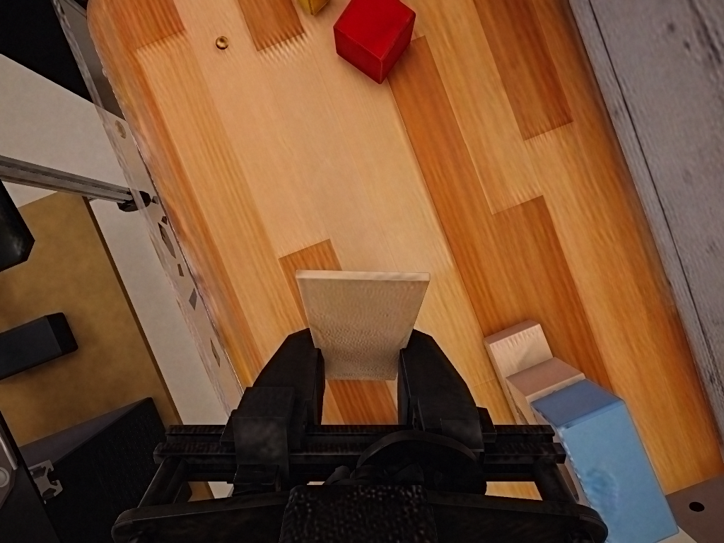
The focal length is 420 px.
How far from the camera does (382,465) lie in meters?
0.091

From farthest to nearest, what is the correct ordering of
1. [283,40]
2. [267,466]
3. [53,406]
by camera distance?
[53,406], [283,40], [267,466]

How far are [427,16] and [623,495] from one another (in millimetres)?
247

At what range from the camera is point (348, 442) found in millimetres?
109

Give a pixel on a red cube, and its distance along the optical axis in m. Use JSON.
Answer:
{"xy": [374, 43], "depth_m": 0.202}

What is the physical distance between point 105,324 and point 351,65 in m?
0.559

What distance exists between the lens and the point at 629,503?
168 millimetres

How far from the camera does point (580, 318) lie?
240 millimetres

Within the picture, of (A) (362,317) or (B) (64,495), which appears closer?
(A) (362,317)

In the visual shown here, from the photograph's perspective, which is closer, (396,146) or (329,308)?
(329,308)

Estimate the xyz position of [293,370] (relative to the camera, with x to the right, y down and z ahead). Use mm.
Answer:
(-19, 28, 120)

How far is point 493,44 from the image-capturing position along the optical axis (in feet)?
0.757

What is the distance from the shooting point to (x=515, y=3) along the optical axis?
230 millimetres

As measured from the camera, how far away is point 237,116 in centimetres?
23.3

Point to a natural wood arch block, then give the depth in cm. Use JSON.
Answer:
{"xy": [536, 379], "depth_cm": 20.8}

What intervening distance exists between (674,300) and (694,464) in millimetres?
97

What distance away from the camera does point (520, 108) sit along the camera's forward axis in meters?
0.233

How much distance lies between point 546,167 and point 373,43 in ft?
0.378

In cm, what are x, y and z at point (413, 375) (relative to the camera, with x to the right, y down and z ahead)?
(1.4, 2.9, 11.7)
